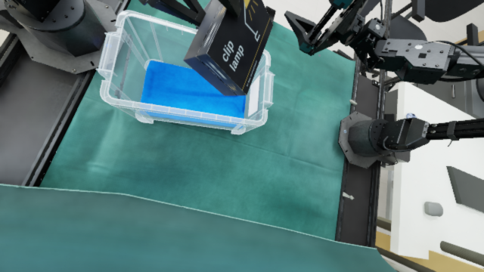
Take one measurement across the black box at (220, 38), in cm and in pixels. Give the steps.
Real span ≈ 10.4 cm
Opposite edges: (197, 30), (262, 55)
Span in pixels = √((262 - 197)² + (55 - 30)²) = 70 px
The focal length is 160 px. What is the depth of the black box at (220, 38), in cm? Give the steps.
Depth = focal length × real span / span in pixels = 160 × 10.4 / 70 = 23.8 cm
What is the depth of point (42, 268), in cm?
21.2
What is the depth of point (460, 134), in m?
0.36
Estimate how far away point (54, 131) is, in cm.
35.4
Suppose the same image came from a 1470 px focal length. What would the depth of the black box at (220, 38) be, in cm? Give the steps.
Depth = focal length × real span / span in pixels = 1470 × 10.4 / 70 = 218.4 cm
